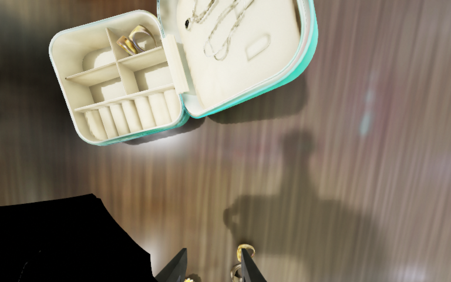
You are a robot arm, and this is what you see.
Relative to the gripper, how far over to the left or right is the gold ring at (132,37)?
A: left 7.2 centimeters
B: right 7.2 centimeters
A
Given the gripper's current pointing direction, how far ahead of the fingertips is the gold ring at (132,37)?
A: 6.9 centimeters
B: 3.4 centimeters
C: 4.8 centimeters
B
If the end effector wanted to touch the silver necklace at (188,21), how should it shift along each of its own axes?
A: left 2.0 centimeters / down 17.5 centimeters / forward 2.1 centimeters
B: left 2.0 centimeters / up 17.5 centimeters / forward 2.1 centimeters
C: right 2.0 centimeters / down 17.5 centimeters / forward 2.1 centimeters
D: right 2.0 centimeters / up 17.5 centimeters / forward 2.1 centimeters
B
Compute the lateral displacement of the point at (127,54) from the center of the fingertips.
A: left 8.7 centimeters
B: right 8.7 centimeters
A
sideways move needed to align with the point at (236,280)?
A: right 2.1 centimeters
B: left 2.1 centimeters
A
